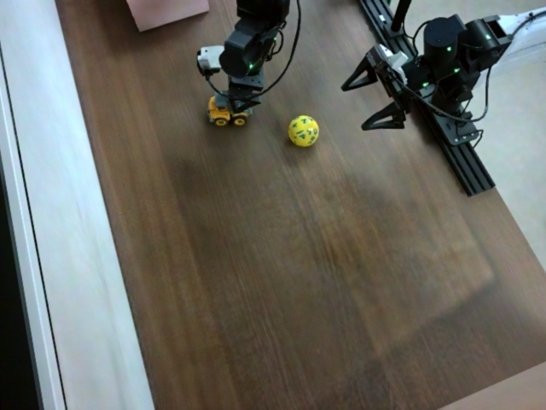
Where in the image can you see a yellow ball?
[306, 132]

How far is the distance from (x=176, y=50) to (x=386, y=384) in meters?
0.887

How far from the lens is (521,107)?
1919 millimetres

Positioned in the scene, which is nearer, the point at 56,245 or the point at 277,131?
the point at 56,245

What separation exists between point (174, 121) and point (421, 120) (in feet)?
1.862

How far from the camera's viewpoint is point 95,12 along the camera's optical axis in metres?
1.186

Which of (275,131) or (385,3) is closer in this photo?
(275,131)

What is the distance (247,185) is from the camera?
100.2cm

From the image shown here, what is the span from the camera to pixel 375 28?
1.134 m

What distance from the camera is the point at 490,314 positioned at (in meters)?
0.892

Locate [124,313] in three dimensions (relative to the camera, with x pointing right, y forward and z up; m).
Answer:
(-0.275, 0.861, -0.200)

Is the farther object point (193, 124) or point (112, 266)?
point (193, 124)

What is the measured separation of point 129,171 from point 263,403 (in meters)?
0.556

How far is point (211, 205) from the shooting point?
98.7 centimetres

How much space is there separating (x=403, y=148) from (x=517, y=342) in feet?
1.487

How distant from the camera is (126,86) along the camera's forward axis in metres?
1.101

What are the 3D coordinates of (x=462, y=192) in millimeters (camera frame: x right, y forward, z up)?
(409, 987, 27)

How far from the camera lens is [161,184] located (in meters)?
1.006
